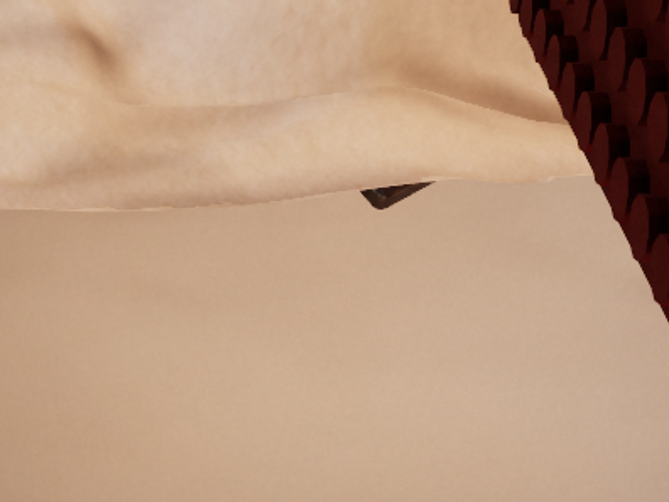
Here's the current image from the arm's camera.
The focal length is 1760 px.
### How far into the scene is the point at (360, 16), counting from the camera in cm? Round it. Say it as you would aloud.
Thirty-one centimetres

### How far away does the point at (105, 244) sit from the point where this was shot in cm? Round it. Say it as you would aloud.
One hundred twenty-nine centimetres

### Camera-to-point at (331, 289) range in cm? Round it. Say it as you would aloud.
One hundred thirty-three centimetres

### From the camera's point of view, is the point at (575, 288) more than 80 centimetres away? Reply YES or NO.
YES

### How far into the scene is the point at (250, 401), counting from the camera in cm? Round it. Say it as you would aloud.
One hundred forty centimetres

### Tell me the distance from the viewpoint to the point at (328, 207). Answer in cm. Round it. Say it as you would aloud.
One hundred twenty-eight centimetres

